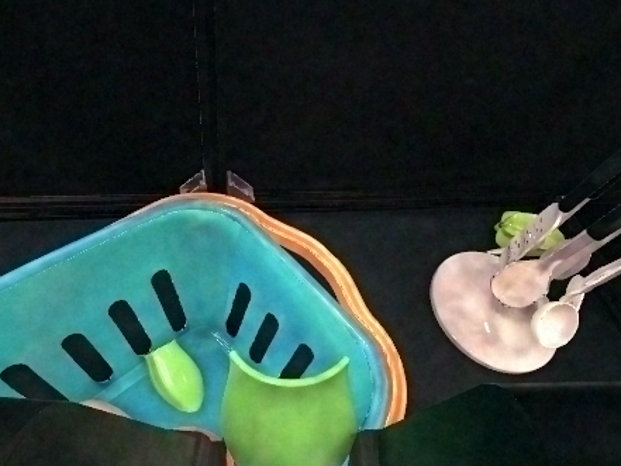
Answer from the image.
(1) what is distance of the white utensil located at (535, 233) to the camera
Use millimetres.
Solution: 297
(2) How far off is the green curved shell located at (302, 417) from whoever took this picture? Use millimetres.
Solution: 71
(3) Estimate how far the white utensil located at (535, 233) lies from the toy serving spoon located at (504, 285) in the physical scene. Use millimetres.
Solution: 52
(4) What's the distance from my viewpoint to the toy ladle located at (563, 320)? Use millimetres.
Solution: 315
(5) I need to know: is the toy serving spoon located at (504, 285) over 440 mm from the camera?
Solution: No.
